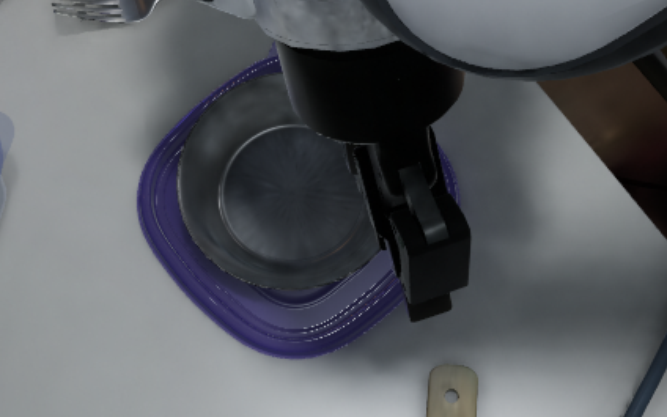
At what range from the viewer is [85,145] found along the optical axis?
67.1 centimetres

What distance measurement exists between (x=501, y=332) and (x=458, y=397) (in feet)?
0.154

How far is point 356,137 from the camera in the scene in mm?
438

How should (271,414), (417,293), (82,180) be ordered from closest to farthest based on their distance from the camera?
(417,293) < (271,414) < (82,180)

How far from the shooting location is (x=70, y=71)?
27.04 inches

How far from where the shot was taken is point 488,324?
0.635 meters

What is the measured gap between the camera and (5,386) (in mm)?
627

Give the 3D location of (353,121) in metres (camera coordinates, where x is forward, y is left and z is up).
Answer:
(0.432, -0.008, 0.034)

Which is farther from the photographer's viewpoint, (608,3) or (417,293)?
(417,293)

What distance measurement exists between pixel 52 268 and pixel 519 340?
27.4 centimetres

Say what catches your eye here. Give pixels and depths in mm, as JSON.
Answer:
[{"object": "silver fork", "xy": [139, 8], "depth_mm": 698}]

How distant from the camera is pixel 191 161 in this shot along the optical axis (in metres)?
0.639

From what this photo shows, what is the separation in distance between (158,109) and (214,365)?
0.537 ft

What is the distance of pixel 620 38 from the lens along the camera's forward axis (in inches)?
10.23

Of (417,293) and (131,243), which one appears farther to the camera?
(131,243)

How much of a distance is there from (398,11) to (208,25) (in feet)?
1.462

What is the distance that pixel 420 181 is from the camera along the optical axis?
1.476 feet

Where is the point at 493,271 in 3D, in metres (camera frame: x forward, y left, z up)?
(0.645, -0.092, -0.036)
